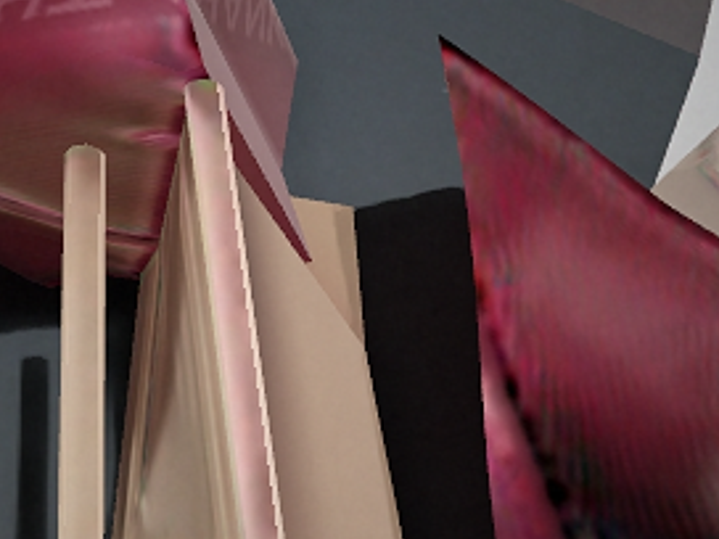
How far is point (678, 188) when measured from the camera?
0.931 feet

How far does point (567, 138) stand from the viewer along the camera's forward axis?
0.773 feet

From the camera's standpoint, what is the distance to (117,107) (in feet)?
0.612

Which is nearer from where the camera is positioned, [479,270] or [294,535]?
[294,535]

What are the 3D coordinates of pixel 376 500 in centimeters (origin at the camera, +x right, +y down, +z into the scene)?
(0.3, 4.4, 24.5)

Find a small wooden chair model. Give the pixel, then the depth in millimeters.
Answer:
[289, 498], 183 millimeters

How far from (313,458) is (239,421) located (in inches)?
1.74

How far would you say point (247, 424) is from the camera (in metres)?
0.161

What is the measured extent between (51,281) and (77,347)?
9.8cm

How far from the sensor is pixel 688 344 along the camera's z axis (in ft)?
0.742

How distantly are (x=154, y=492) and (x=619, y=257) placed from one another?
90 millimetres

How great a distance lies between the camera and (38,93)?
181 millimetres

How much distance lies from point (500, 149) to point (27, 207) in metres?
0.082

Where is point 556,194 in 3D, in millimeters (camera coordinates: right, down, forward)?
(34, -13, 227)

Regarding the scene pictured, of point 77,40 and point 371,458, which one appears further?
point 371,458

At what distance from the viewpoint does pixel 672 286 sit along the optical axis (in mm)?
230

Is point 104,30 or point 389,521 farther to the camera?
point 389,521

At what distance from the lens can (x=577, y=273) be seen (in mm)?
223
